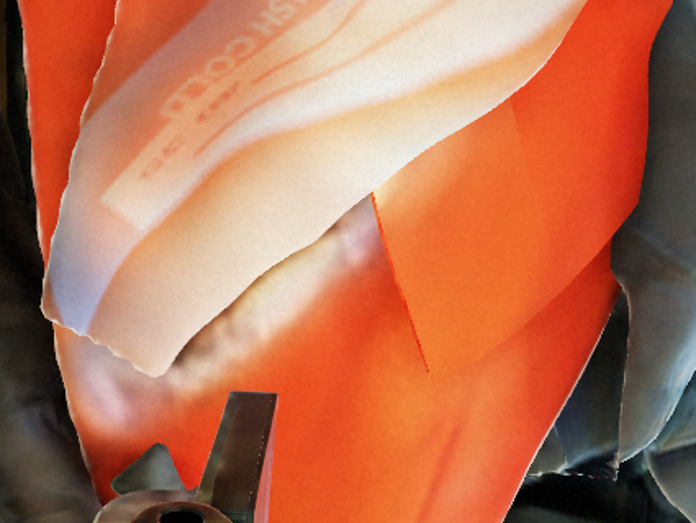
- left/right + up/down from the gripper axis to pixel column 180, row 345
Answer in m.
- 0.077 metres left, then 0.024 metres down
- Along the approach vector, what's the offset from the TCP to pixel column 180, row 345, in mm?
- about 101 millimetres
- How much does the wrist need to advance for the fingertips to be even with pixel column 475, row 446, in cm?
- about 11.8 centimetres
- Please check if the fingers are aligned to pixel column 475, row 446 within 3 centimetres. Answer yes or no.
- no
